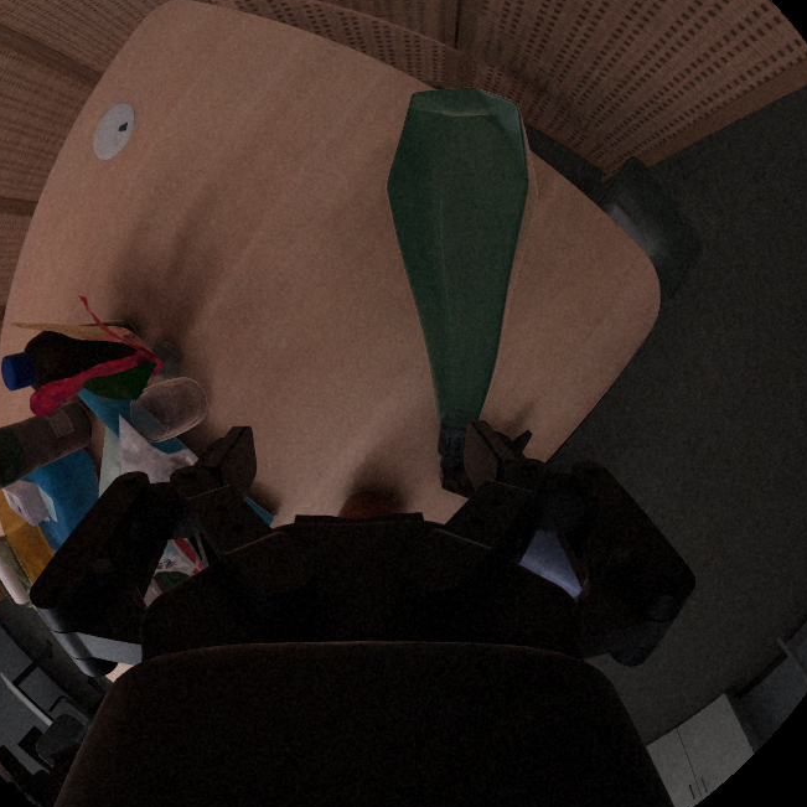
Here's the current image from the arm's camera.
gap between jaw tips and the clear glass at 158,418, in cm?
The gap is 27.5 cm.

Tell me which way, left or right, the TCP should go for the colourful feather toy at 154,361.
It's left for the colourful feather toy at 154,361.

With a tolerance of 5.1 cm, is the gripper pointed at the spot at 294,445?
No.

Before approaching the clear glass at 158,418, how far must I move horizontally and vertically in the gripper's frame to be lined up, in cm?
The gripper should go 20.1 cm to the left and 6.3 cm down.

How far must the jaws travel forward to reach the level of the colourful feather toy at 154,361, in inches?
About 7.2 in.

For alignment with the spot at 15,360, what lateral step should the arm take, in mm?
Something like 281 mm to the left.

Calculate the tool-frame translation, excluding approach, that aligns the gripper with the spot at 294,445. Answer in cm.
To center the spot at 294,445 on the tool axis, the gripper moves 6.3 cm to the left and 9.1 cm down.

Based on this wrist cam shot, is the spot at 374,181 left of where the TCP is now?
No.

